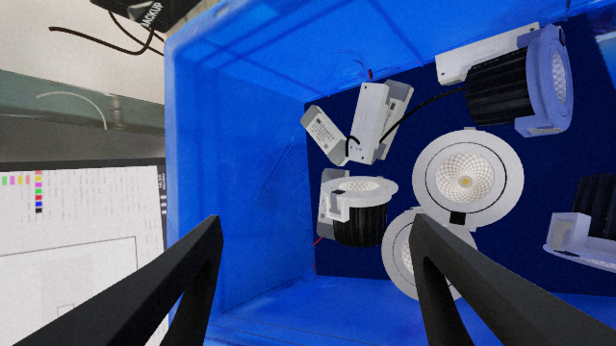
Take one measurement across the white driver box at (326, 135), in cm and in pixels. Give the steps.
Physical size ≈ 3.3 cm
Endpoints: (317, 144), (336, 127)
Apparent size = √((336 - 317)² + (144 - 127)²) = 25 px
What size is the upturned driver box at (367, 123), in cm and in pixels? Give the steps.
Physical size ≈ 9.1 cm
Endpoints: (359, 162), (377, 83)
Apparent size = √((377 - 359)² + (162 - 83)²) = 81 px
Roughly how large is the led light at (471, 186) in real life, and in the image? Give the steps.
Physical size ≈ 8.7 cm
Endpoints: (445, 134), (490, 223)
Apparent size = √((490 - 445)² + (223 - 134)²) = 100 px
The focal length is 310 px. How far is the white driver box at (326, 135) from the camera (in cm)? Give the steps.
Depth = focal length × physical size / apparent size = 310 × 3.3 / 25 = 40.9 cm
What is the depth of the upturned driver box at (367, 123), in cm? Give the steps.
Depth = focal length × physical size / apparent size = 310 × 9.1 / 81 = 34.8 cm
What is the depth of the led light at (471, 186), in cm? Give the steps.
Depth = focal length × physical size / apparent size = 310 × 8.7 / 100 = 27.0 cm
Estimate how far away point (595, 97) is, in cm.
28.0
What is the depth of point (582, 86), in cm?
28.5
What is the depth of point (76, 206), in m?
0.407
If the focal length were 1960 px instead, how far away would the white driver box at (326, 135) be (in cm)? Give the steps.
Depth = focal length × physical size / apparent size = 1960 × 3.3 / 25 = 258.7 cm
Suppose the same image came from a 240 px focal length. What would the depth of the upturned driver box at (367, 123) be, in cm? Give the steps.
Depth = focal length × physical size / apparent size = 240 × 9.1 / 81 = 27.0 cm
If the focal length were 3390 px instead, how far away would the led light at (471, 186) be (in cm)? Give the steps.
Depth = focal length × physical size / apparent size = 3390 × 8.7 / 100 = 294.9 cm
